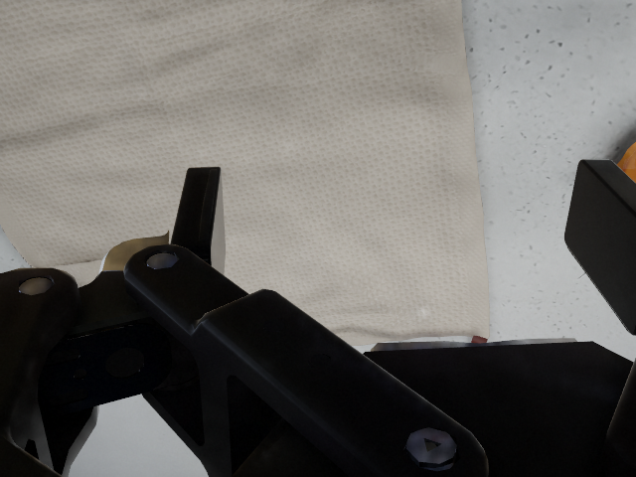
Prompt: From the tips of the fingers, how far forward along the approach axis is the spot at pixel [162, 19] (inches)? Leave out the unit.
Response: 11.6

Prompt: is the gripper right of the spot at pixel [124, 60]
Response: Yep.

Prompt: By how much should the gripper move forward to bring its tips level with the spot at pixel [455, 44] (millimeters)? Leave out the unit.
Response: 268

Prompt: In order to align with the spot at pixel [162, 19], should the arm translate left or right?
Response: left

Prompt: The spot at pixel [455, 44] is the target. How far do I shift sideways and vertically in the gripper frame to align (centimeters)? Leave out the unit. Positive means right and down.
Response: 8.1, 3.7

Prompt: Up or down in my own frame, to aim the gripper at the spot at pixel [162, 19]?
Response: down

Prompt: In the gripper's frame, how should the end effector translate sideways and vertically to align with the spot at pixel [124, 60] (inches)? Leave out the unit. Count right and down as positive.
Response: -4.6, 2.1

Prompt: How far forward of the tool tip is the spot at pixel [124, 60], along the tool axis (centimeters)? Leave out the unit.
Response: 30.3

